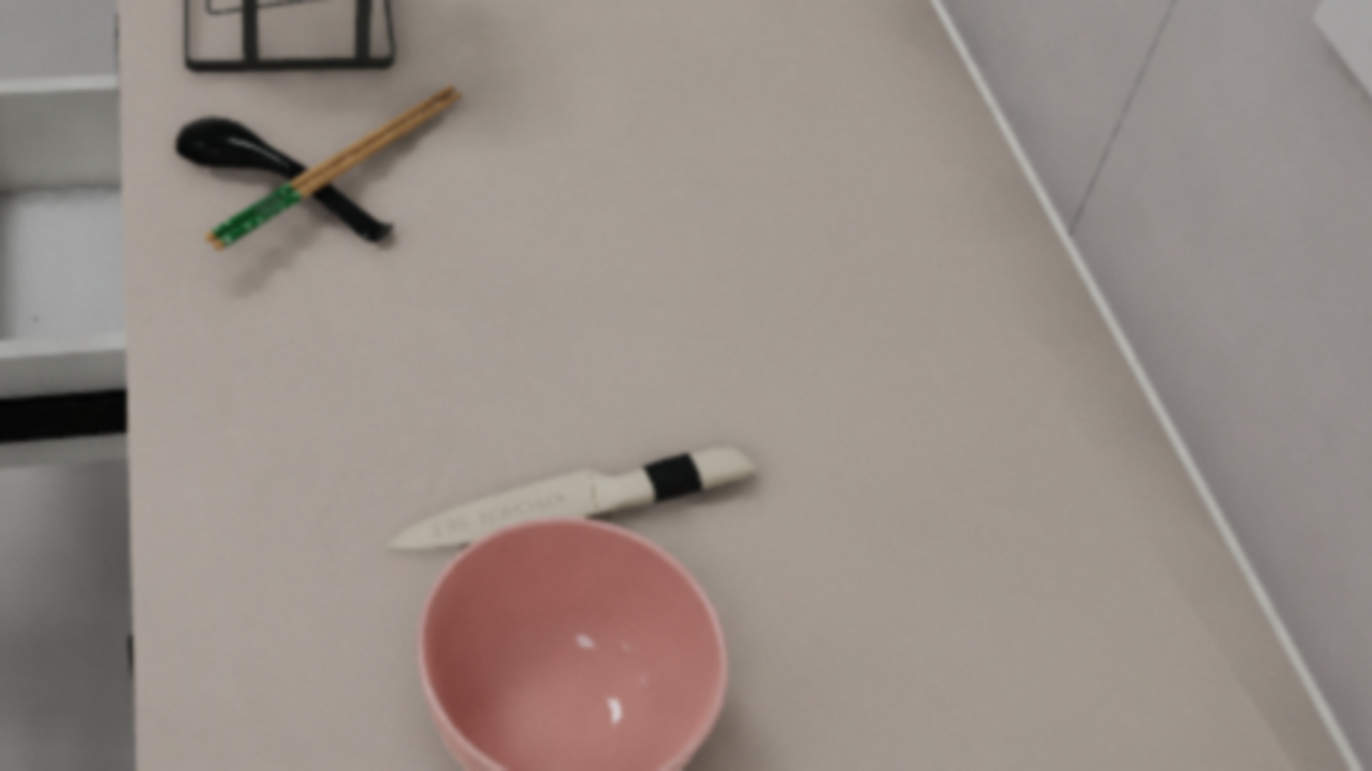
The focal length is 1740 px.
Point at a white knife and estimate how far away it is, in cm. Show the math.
Position in the image: (556, 492)
Endpoints: (401, 532), (750, 459)
Span in pixels = √((750 - 401)² + (532 - 459)²) = 357 px
Real span ≈ 19.5 cm
Depth = focal length · real span / span in pixels = 1740 · 19.5 / 357 = 95.0 cm
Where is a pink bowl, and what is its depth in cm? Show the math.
Position in the image: (530, 671)
Endpoints: (415, 643), (727, 643)
Span in pixels = 727 - 415 = 312 px
Real span ≈ 14.3 cm
Depth = focal length · real span / span in pixels = 1740 · 14.3 / 312 = 79.8 cm
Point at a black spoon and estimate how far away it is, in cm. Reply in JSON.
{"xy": [238, 142], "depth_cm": 108.3}
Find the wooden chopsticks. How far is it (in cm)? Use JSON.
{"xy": [322, 174], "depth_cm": 106.9}
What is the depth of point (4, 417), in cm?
136.6
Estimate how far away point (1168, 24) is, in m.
0.991
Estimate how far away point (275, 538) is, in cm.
90.6
